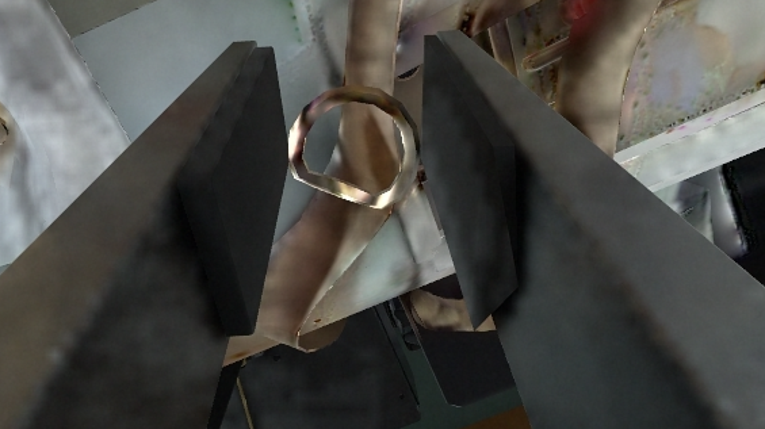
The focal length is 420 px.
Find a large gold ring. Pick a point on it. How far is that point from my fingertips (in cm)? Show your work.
Where the fingertips would meet: pixel (350, 101), depth ≈ 7.9 cm
Large gold ring: pixel (326, 184), depth ≈ 8.3 cm
Ahead = object depth − fingertip depth = 8.3 − 7.9 = 0.4 cm
Right of the fingertips ≈ -0.5 cm
Down from the fingertips ≈ 1.6 cm
Straight-line distance = √(ahead² + right² + down²) = √(0.4² + (-0.5)² + 1.6²) = 1.7 cm
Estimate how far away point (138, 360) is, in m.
0.030
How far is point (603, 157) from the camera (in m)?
0.036
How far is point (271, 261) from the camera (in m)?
0.136
